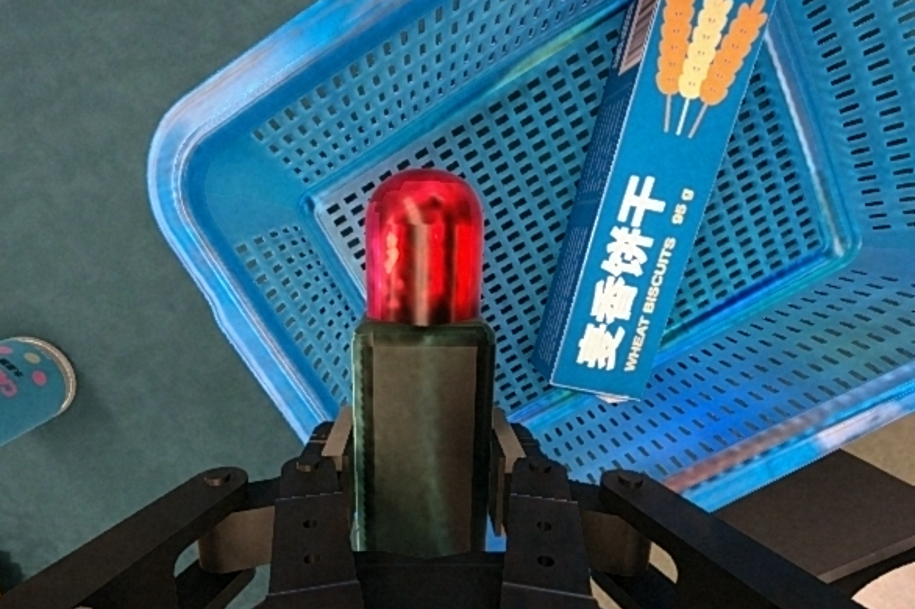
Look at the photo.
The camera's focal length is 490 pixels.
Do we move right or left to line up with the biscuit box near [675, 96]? That's right.
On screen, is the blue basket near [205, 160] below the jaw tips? No.
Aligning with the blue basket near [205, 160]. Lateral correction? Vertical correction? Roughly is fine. 8 cm to the left and 9 cm up in the gripper's own frame.
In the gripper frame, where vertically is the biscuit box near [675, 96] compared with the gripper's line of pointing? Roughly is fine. Target offset 12 cm up.
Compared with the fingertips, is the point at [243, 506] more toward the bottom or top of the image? The point at [243, 506] is closer to the bottom edge than the fingertips.
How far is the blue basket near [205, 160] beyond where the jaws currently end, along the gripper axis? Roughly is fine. Around 7 cm to go.
